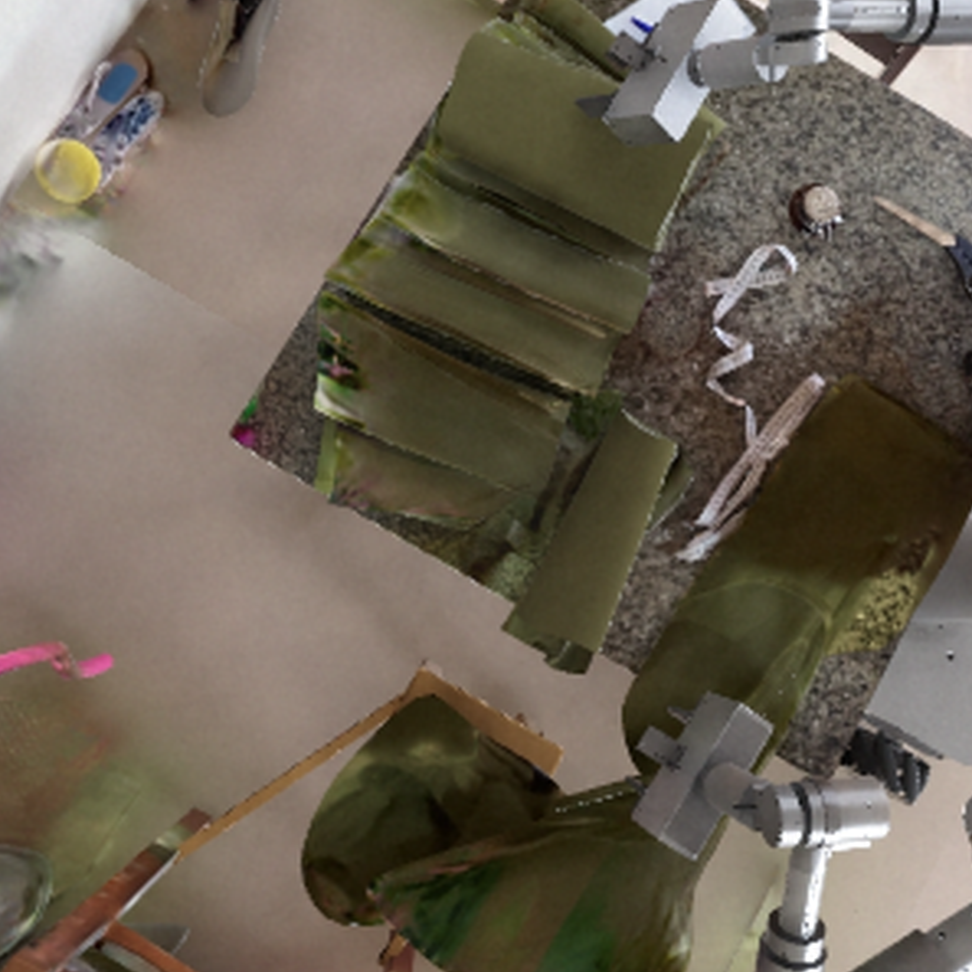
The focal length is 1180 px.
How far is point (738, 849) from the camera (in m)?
2.218
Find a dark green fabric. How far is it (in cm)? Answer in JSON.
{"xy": [855, 472], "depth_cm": 153.9}
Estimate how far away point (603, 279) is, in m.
1.359
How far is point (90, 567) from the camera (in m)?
2.122
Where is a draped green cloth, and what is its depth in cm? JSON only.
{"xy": [505, 927], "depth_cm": 154.0}
